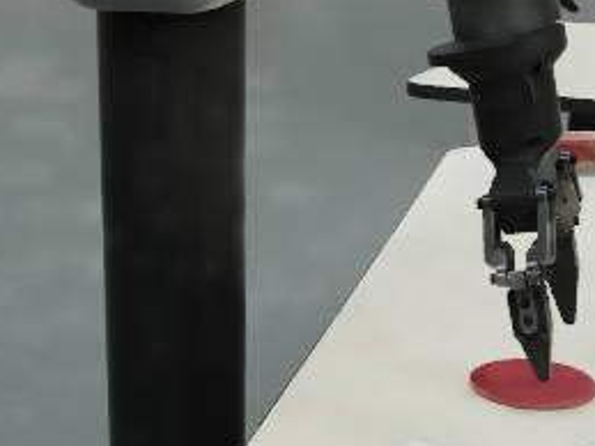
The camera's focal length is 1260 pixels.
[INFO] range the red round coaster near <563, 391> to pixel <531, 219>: 8.1 inches
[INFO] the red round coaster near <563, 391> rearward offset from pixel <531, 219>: 6.3 inches
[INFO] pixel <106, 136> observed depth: 42.7 inches
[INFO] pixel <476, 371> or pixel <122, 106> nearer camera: pixel <476, 371>
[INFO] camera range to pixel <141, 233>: 42.6 inches
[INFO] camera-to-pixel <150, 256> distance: 42.7 inches
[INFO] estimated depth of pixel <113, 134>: 42.4 inches
